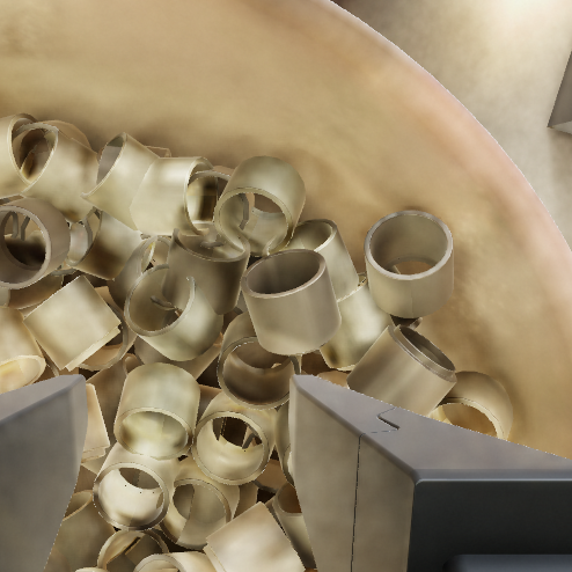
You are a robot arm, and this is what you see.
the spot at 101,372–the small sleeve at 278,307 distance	9.4 centimetres
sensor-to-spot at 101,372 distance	32.6 centimetres
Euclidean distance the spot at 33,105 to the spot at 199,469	14.0 centimetres
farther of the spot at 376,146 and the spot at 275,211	the spot at 275,211
